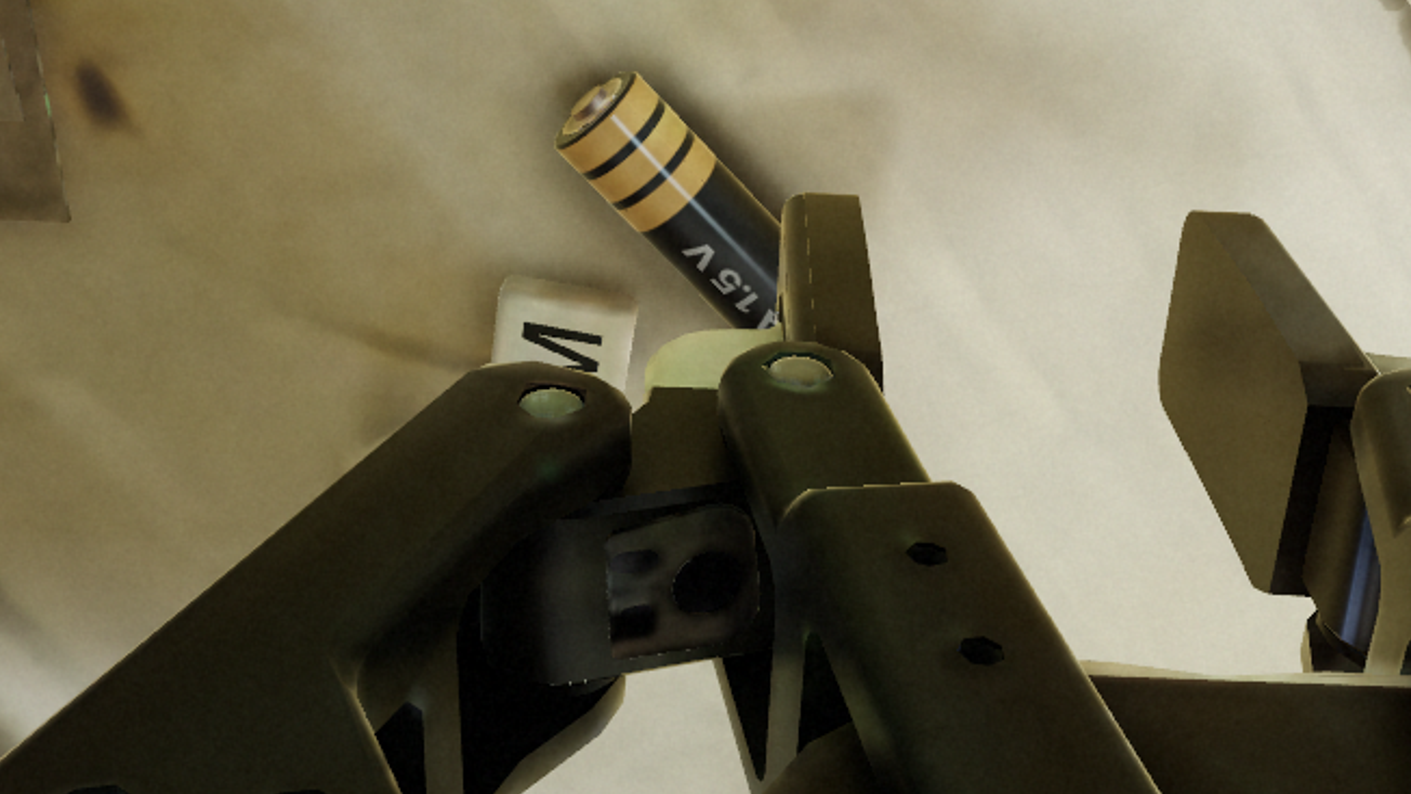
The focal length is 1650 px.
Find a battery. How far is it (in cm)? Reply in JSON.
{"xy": [674, 178], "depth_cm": 20.6}
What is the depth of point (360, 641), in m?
0.09
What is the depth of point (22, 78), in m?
0.22
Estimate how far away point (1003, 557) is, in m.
0.10
